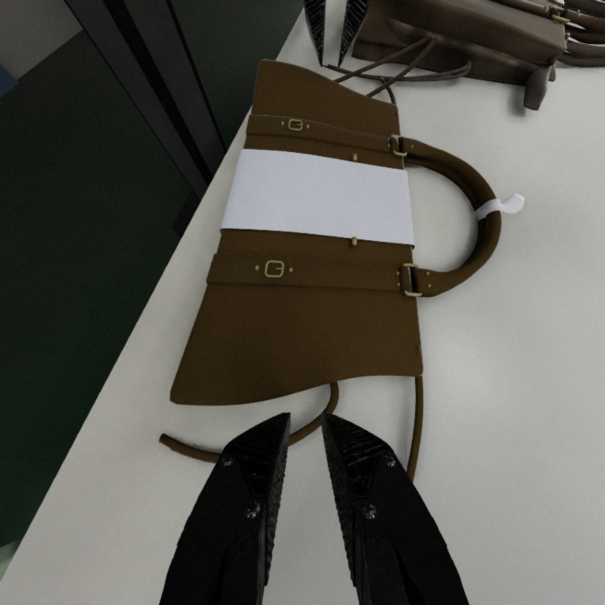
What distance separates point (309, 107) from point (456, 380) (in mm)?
380

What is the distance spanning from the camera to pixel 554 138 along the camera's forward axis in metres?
0.278

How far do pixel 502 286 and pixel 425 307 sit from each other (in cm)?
10.0

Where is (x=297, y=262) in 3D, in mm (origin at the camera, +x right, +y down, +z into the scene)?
(-5, -39, 173)

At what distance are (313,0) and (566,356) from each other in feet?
1.655

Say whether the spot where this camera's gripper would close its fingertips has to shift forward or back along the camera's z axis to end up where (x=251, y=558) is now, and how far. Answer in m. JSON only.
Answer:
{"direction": "back", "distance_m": 0.082}

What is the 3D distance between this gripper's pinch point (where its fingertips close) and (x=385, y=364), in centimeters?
8.4

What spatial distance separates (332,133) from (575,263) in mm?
346

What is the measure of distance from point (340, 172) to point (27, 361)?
5.340 ft

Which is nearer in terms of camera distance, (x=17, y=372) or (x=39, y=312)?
(x=17, y=372)

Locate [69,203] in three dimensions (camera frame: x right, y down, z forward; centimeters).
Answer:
(-152.2, -64.6, 114.4)

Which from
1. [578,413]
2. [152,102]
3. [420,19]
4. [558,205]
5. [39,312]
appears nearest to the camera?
[578,413]

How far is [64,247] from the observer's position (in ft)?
3.451

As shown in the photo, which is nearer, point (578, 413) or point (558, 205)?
point (578, 413)

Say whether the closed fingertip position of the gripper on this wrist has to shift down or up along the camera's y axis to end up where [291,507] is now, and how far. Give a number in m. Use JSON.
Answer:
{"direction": "down", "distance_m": 0.092}

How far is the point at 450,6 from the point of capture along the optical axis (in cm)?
26.7

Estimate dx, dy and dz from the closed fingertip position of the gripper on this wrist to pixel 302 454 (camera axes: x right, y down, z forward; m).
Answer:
(-0.002, 0.055, 0.034)

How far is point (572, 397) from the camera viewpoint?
0.175 m

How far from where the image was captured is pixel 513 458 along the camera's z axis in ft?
0.528

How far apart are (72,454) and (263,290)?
232 mm

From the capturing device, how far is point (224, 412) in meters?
0.171

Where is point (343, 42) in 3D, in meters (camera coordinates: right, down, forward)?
(0.055, -0.347, 0.233)

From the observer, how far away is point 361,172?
220mm

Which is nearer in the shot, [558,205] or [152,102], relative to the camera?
[558,205]

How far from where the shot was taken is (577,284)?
0.208m

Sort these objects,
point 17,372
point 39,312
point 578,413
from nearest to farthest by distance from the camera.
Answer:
point 578,413 < point 17,372 < point 39,312

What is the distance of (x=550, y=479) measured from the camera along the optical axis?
0.156 metres
